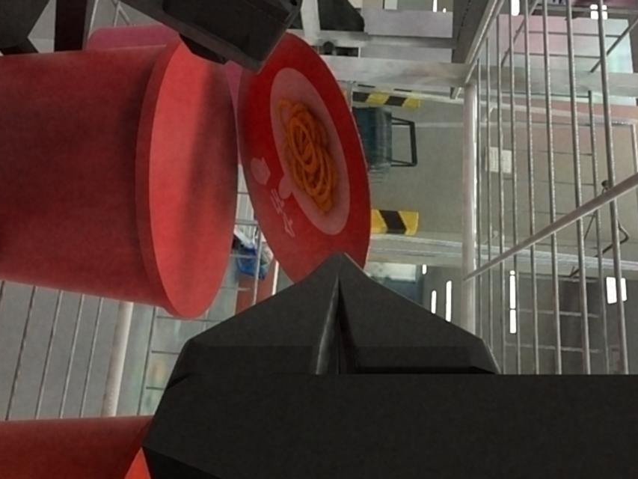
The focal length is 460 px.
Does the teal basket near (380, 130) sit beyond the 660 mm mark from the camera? Yes
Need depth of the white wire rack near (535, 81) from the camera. 374 mm
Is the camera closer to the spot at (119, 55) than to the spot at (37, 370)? Yes
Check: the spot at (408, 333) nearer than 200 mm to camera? Yes
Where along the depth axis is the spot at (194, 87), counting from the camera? 165 mm
